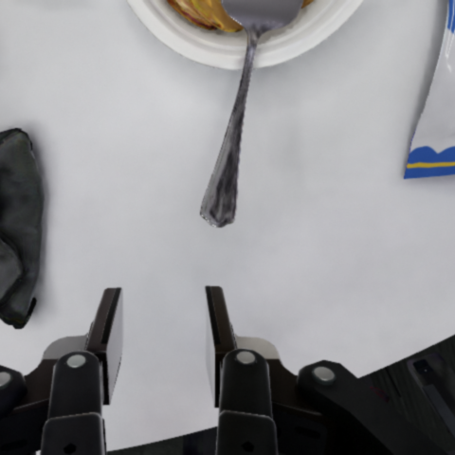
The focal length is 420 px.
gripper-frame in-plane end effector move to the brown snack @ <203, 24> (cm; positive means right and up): +2, +10
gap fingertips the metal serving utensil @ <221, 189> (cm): 10
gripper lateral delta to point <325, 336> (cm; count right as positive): +15
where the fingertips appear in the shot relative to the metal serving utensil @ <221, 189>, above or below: below
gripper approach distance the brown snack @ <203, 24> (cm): 16
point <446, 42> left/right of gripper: right
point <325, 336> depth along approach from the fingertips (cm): 19
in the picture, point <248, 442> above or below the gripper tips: below
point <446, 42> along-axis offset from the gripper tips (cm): 16
